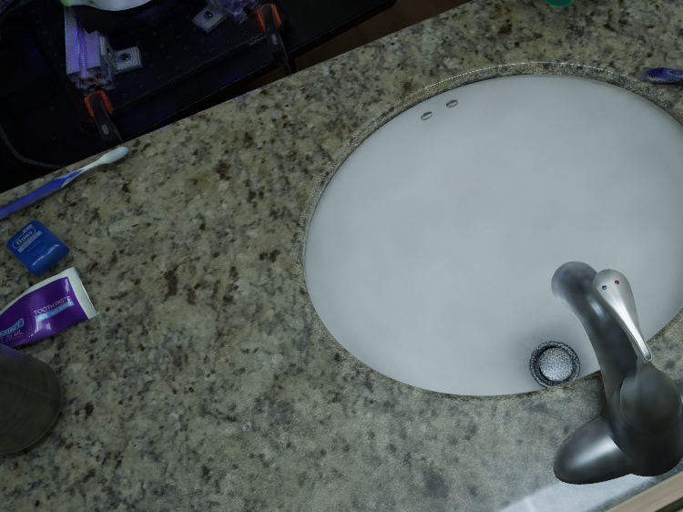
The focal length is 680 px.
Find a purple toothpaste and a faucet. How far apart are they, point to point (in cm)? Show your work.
Purple toothpaste: at (28, 314), depth ≈ 64.7 cm
Faucet: at (609, 287), depth ≈ 49.9 cm
Gap across the image ≈ 51.0 cm
Depth gap = 64.7 − 49.9 = 14.8 cm
Straight-line distance = √(gap across the image² + depth gap²) = √(51.0² + 14.8²) = 53.1 cm
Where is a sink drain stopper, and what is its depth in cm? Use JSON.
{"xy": [561, 370], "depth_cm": 75.1}
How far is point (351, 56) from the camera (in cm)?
77.1
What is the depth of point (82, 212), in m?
0.712
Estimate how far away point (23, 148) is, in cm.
90.1
